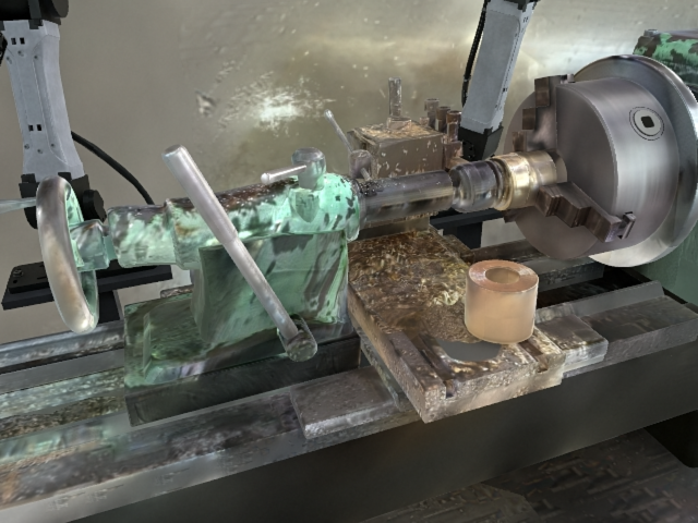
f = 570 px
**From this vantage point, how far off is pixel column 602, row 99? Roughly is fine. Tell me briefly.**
The depth of pixel column 602, row 99 is 50 centimeters.

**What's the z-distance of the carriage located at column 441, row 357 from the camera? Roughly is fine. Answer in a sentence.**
The photo places the carriage located at column 441, row 357 at a depth of 42 centimeters.

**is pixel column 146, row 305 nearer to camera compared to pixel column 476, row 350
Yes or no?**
No.

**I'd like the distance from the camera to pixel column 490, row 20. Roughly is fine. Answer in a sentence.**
Pixel column 490, row 20 appears at a camera distance of 83 centimeters.

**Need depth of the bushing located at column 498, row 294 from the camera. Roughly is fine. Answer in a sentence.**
The z-distance from the camera to the bushing located at column 498, row 294 is 42 centimeters.

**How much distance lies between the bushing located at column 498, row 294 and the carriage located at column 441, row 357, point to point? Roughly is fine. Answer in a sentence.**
Going straight from the bushing located at column 498, row 294 to the carriage located at column 441, row 357 covers 6 centimeters.

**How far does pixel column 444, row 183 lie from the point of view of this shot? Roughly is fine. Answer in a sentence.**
Seen from the camera, pixel column 444, row 183 lies at a depth of 51 centimeters.

